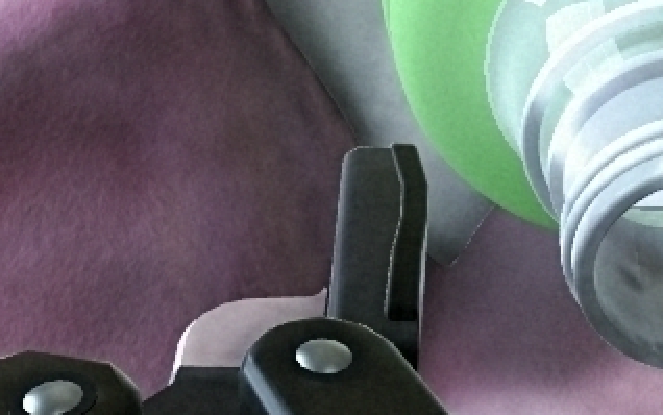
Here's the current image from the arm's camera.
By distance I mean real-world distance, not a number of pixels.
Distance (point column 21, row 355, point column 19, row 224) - 23 cm
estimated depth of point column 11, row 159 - 34 cm
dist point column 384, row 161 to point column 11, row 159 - 20 cm
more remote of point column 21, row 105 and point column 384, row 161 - Point column 21, row 105
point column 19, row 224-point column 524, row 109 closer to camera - Point column 524, row 109
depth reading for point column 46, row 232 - 34 cm
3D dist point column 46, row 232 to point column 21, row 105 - 3 cm
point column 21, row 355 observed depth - 12 cm
